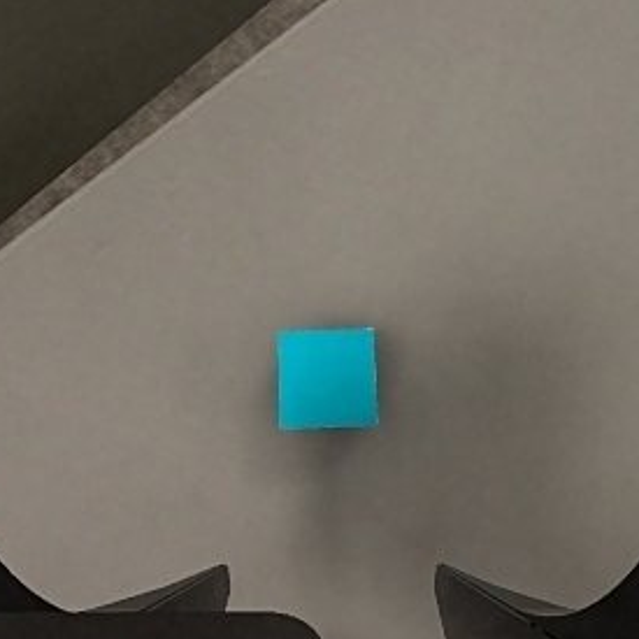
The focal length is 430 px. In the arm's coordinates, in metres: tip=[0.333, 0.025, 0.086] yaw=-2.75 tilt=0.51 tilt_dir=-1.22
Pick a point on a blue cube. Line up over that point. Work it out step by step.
Blue cube: pixel (326, 386)
Spot straight below the gripper: (331, 519)
Error right in the image ≈ -0.002 m
Error up in the image ≈ 0.064 m
Image right, in the arm's axes = (cos(yaw), sin(yaw)) = (cos(-2.75), sin(-2.75)) = (-0.924, -0.382)
Image up, in the arm's axes = (-sin(yaw), cos(yaw)) = (0.382, -0.924)
Move = error right × image right + error up × image up = -0.002 × (-0.924, -0.382) + 0.064 × (0.382, -0.924) = (0.026, -0.058) m
Goal = tip + move = (0.333, 0.025) + (0.026, -0.058) = (0.359, -0.033) m
Distance to move = √(0.026² + (-0.058)²) = 0.064 m
Lined up to begin with (within 0.02 m)? 0.064 ≥ 0.02, so no
